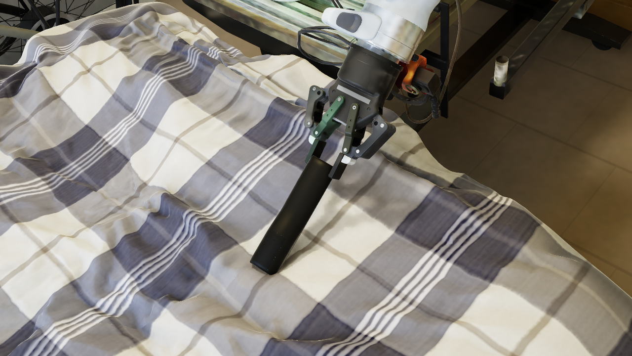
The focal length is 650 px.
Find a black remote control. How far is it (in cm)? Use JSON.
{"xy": [310, 194], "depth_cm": 88.7}
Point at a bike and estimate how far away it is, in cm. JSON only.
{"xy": [27, 28], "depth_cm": 202.2}
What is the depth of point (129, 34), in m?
1.373
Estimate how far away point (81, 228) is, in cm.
102.6
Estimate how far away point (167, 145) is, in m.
1.102
